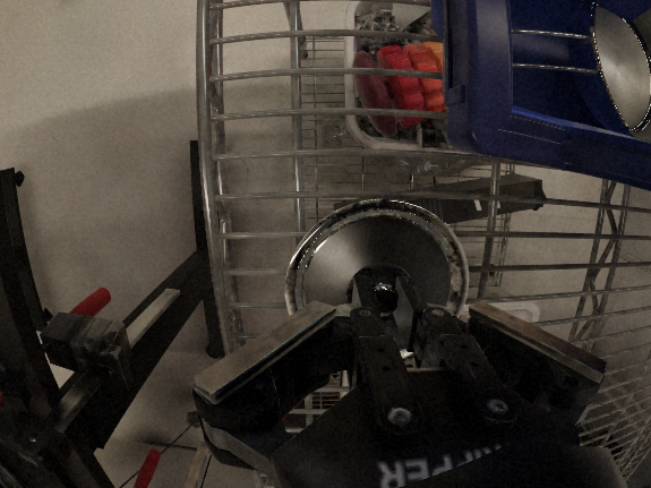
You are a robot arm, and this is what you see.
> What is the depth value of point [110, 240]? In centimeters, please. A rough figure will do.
90 cm
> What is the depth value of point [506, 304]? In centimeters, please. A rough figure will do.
64 cm
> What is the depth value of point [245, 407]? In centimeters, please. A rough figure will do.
7 cm
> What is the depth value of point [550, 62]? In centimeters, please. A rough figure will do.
14 cm
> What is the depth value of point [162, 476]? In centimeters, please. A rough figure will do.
101 cm
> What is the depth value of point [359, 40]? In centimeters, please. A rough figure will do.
57 cm
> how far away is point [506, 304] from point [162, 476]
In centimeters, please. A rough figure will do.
137 cm
